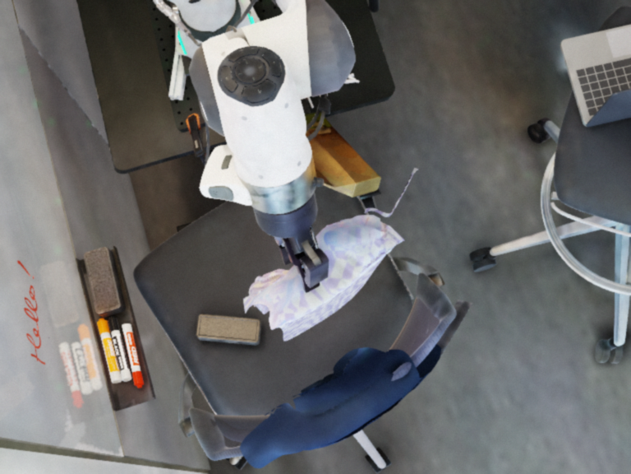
[request] What distance is the orange marker at (108, 354) from the camera at?
[reply] 1.66m
[request] depth from camera for the point at (41, 129)
[reply] 1.78m
[request] How far off is the orange marker at (108, 354) from the patterned cloth at (286, 298)?
[reply] 0.64m
[request] Find how much deeper the office chair at (599, 158) is than the dark garment at (264, 443) in this image.
[reply] 0.55m
[request] How much distance separates the camera from the patterned cloth at (286, 298)?
[reply] 1.15m
